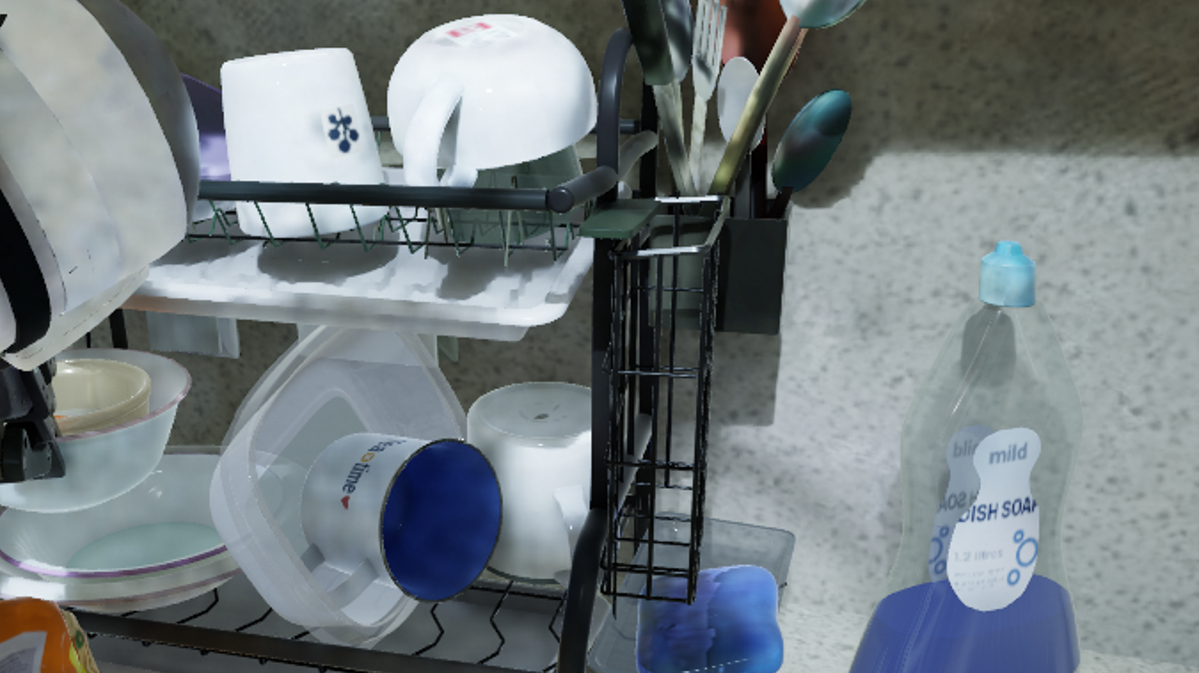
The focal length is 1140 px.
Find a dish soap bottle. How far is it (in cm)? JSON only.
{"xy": [968, 556], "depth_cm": 65.5}
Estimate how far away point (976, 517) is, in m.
0.647
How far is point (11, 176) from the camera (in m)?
0.306
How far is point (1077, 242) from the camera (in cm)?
67.3
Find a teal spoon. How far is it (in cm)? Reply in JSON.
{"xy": [819, 125], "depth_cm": 64.1}
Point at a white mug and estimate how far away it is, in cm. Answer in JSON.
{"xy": [361, 487], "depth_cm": 65.1}
